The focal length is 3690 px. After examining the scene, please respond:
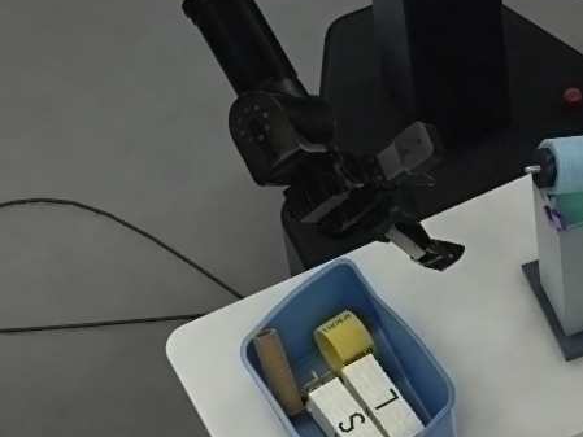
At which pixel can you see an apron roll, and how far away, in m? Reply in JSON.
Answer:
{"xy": [573, 160], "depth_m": 4.477}

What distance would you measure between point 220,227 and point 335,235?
0.458 meters

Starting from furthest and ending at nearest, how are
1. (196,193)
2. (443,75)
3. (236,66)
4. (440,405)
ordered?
(196,193) > (443,75) > (440,405) > (236,66)

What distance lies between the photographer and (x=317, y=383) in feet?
15.523

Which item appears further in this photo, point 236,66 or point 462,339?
point 462,339

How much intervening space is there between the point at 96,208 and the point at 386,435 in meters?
1.407

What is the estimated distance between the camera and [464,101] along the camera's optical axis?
548.2cm

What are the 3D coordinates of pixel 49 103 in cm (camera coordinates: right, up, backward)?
(-39.6, 19.0, -607.2)

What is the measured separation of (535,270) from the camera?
15.788ft

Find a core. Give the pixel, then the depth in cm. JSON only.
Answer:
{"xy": [283, 385], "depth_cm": 469.4}

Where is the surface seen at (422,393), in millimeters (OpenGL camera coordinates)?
(167, -224, -4708)

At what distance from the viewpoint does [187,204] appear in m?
5.925

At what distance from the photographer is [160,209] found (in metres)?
5.924

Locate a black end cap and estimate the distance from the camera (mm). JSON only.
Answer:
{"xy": [540, 158], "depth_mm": 4490}

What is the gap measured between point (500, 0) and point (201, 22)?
1065 mm

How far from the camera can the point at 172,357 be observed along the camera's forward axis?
480.7cm

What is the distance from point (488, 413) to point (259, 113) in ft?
2.122

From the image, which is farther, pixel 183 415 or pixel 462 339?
pixel 183 415

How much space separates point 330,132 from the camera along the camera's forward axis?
433.0 cm

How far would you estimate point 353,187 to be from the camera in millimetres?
4357
